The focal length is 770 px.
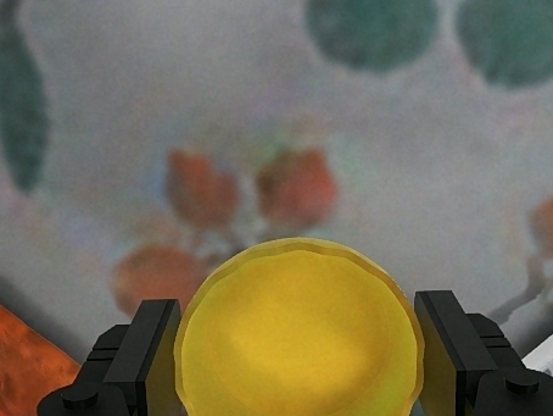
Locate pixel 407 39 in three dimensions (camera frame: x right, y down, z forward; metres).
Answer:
(0.036, -0.046, 0.208)

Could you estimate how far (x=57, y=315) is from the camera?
0.762 ft

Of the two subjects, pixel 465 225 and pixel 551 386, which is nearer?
pixel 551 386

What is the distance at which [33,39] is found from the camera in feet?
0.70

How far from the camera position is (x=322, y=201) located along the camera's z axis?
0.724 feet

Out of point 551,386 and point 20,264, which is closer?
point 551,386

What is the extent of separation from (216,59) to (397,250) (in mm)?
76

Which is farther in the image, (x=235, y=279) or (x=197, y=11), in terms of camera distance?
(x=197, y=11)

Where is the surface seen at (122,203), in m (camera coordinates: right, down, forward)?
(-0.044, -0.001, 0.223)

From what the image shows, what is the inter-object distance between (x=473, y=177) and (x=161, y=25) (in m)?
0.10

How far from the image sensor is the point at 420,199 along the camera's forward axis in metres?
0.22

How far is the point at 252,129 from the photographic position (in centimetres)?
21.6

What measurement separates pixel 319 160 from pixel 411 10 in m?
0.05

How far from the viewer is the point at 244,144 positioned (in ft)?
0.71

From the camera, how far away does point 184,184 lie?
0.725ft

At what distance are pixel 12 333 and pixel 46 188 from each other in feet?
0.14

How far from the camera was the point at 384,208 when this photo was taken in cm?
22.1
